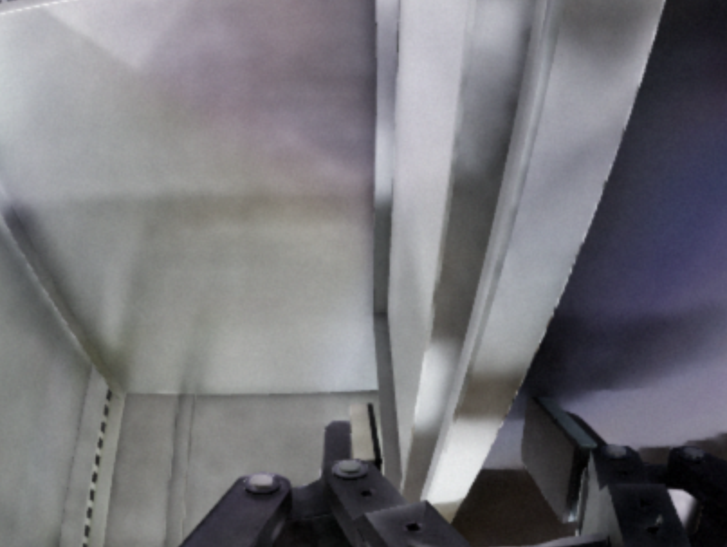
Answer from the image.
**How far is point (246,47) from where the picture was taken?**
Relative to the camera, point (246,47) sits at a depth of 15.4 in.

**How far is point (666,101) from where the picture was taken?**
Relative to the camera, point (666,101) sits at a depth of 3.3 in.

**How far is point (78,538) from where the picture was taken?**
Relative to the camera, point (78,538) sits at a depth of 23.3 in.

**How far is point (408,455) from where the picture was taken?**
Relative to the camera, point (408,455) sits at a depth of 10.7 in.

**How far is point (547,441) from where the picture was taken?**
Relative to the camera, point (547,441) sits at a depth of 5.6 in.

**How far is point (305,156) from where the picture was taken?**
Relative to the camera, point (305,156) sits at a depth of 18.7 in.

